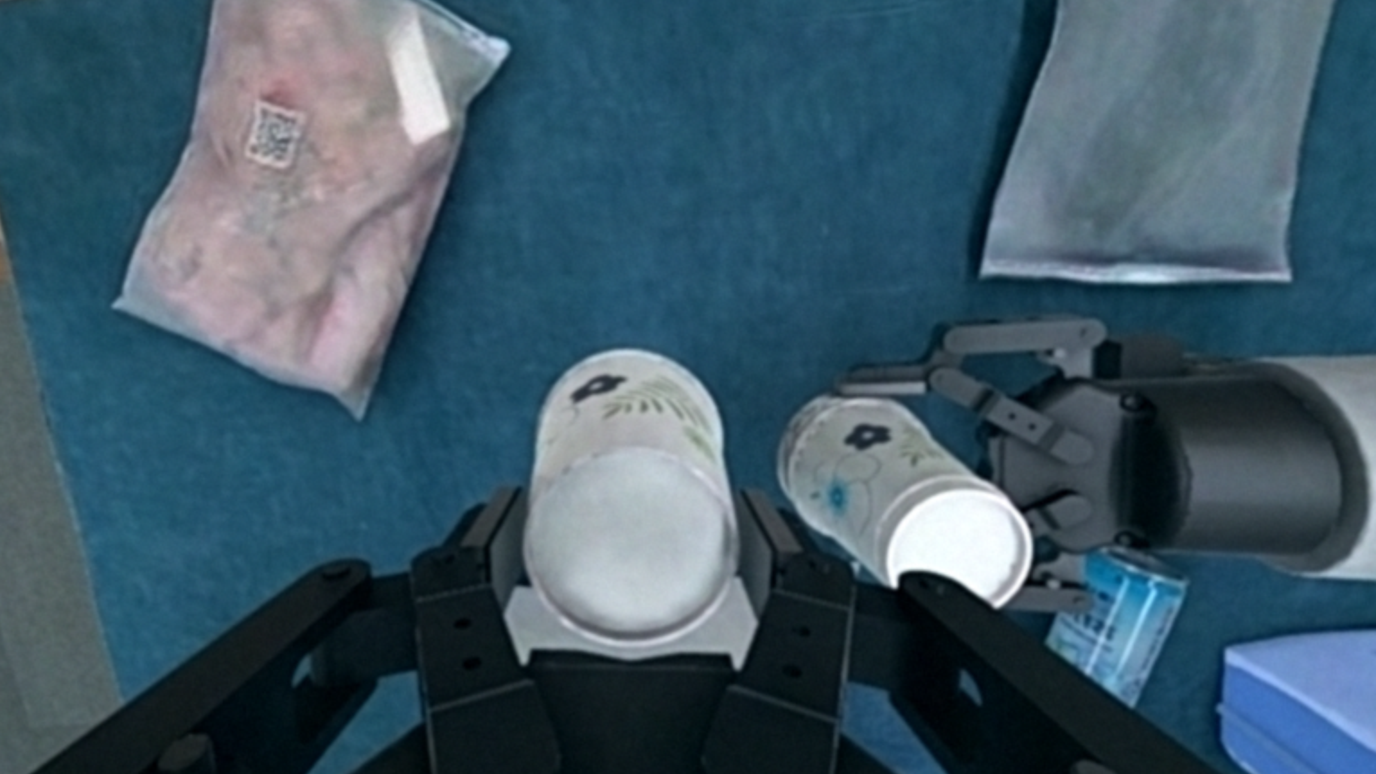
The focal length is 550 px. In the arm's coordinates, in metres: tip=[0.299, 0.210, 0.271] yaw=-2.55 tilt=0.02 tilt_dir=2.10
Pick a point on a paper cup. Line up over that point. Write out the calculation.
Paper cup: at (839, 455)
Where the gripper would land: (630, 362)
Error right in the picture ≈ 0.091 m
Error up in the picture ≈ -0.011 m
Picture right, in the arm's axes = (cos(yaw), sin(yaw)) = (cos(-2.55), sin(-2.55)) = (-0.830, -0.558)
Picture up, in the arm's axes = (-sin(yaw), cos(yaw)) = (0.558, -0.830)
Move = error right * picture right + error up * picture up = 0.091 * (-0.830, -0.558) + (-0.011) * (0.558, -0.830) = (-0.082, -0.042) m
New position = tip + move = (0.299, 0.210) + (-0.082, -0.042) = (0.217, 0.168) m
Distance to move = sqrt((-0.082)^2 + (-0.042)^2) = 0.092 m
Already lined up (within 0.02 m)? 0.092 >= 0.02, so no
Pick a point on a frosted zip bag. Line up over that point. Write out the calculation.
Frosted zip bag: at (236, 243)
Where the gripper would land: (630, 362)
Error right in the picture ≈ -0.249 m
Error up in the picture ≈ 0.084 m
Picture right, in the arm's axes = (cos(yaw), sin(yaw)) = (cos(-2.55), sin(-2.55)) = (-0.830, -0.558)
Picture up, in the arm's axes = (-sin(yaw), cos(yaw)) = (0.558, -0.830)
Move = error right * picture right + error up * picture up = -0.249 * (-0.830, -0.558) + 0.084 * (0.558, -0.830) = (0.254, 0.069) m
New position = tip + move = (0.299, 0.210) + (0.254, 0.069) = (0.553, 0.279) m
Distance to move = sqrt(0.254^2 + 0.069^2) = 0.263 m
Already lined up (within 0.02 m)? 0.263 >= 0.02, so no
